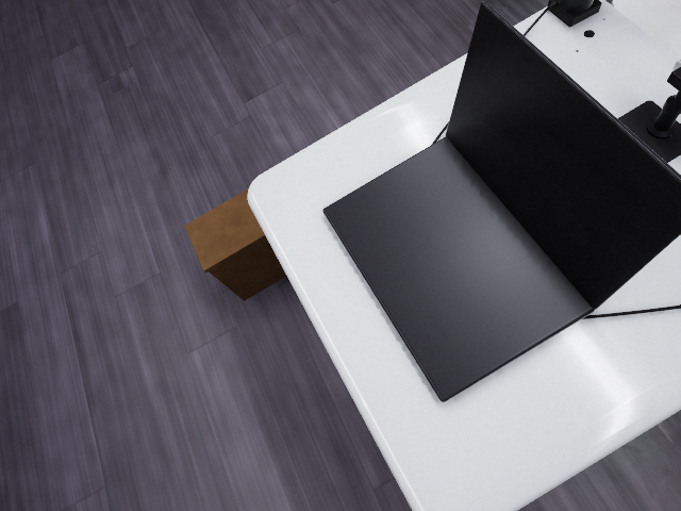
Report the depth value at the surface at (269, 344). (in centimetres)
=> ~160.0 centimeters.
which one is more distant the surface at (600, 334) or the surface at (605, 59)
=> The surface at (605, 59).
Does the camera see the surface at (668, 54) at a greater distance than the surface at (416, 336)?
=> Yes.
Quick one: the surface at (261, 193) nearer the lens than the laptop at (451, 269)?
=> No.
